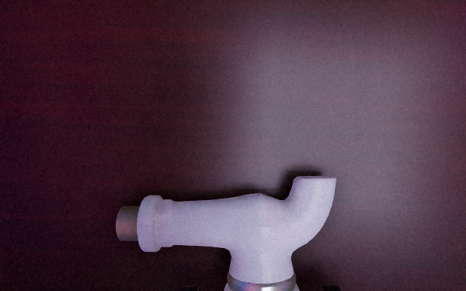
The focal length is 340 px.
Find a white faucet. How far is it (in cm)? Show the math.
Position in the image: (253, 230)
Endpoints: (116, 233), (317, 233)
Size in the image = 317 - 116 = 201 px
Actual size: about 9.6 cm
Distance from the camera = focal length * actual size / size in the image = 340 * 9.6 / 201 = 16.2 cm
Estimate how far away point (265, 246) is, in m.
0.15
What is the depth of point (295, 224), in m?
0.16
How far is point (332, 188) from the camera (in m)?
0.16
